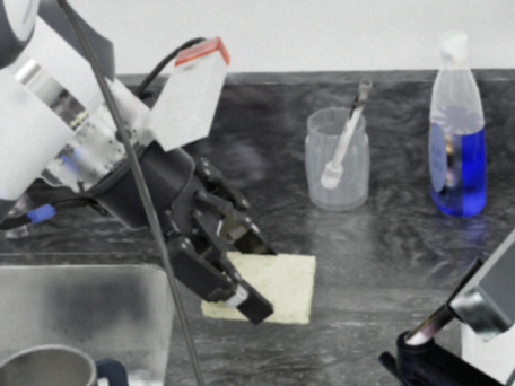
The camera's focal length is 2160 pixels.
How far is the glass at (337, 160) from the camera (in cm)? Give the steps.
Actual size ≈ 9.3 cm
Opposite edges: (337, 107), (337, 211)
Size in the image = 211 - 107 = 104 px
Distance from the camera = focal length * actual size / size in the image = 2160 * 9.3 / 104 = 193.2 cm
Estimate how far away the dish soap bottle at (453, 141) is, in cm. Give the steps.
Actual size ≈ 5.0 cm
Opposite edges: (429, 141), (485, 141)
Size in the image = 485 - 429 = 56 px
Distance from the camera = focal length * actual size / size in the image = 2160 * 5.0 / 56 = 192.9 cm
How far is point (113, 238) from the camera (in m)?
1.907
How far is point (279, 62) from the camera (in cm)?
193.7
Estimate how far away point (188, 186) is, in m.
1.730
